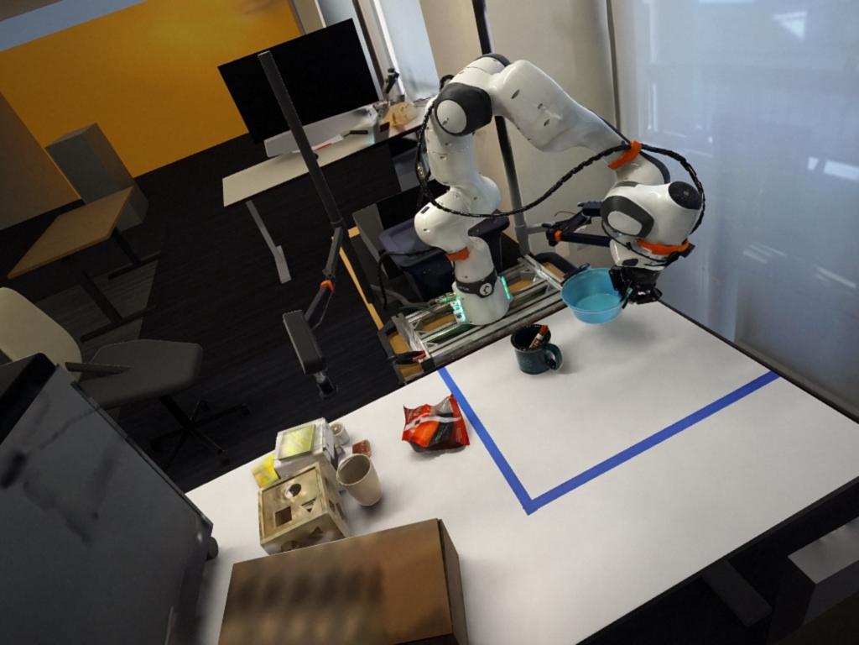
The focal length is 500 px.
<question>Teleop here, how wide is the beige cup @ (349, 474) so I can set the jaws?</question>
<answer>3.1 inches</answer>
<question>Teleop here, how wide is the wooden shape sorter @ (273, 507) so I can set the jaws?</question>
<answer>4.7 inches</answer>
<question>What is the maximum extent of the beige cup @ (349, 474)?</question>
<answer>4.6 inches</answer>
